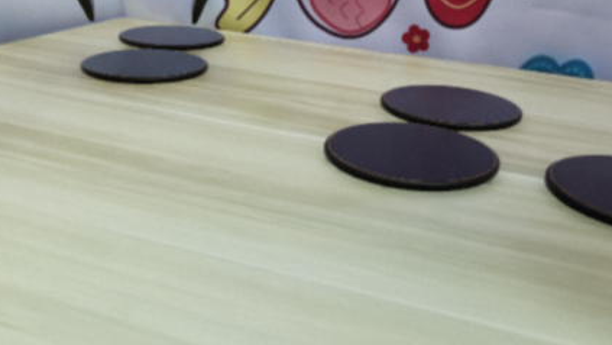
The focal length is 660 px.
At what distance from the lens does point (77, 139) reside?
1.403ft

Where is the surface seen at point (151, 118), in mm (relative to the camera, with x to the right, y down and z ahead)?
(-111, -39, 475)

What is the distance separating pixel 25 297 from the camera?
262mm

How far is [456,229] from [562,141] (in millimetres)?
183

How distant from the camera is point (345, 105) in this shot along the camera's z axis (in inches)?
20.87

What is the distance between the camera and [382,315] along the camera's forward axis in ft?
0.862

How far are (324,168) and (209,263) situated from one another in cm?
12.9

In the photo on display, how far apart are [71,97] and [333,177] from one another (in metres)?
0.237

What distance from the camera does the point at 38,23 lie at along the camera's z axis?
0.703 m

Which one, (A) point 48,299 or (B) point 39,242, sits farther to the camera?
(B) point 39,242

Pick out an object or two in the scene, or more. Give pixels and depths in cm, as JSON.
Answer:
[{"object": "black round coaster", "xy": [100, 67], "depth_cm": 57.7}]

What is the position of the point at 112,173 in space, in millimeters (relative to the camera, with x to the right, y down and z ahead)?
(-111, 0, 381)

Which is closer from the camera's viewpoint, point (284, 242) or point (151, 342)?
point (151, 342)

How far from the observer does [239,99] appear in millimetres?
530

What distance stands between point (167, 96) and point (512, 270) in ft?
1.059

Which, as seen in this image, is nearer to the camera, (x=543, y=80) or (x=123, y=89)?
(x=123, y=89)

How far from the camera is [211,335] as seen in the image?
245 mm

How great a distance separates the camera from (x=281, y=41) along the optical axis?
74.8 centimetres
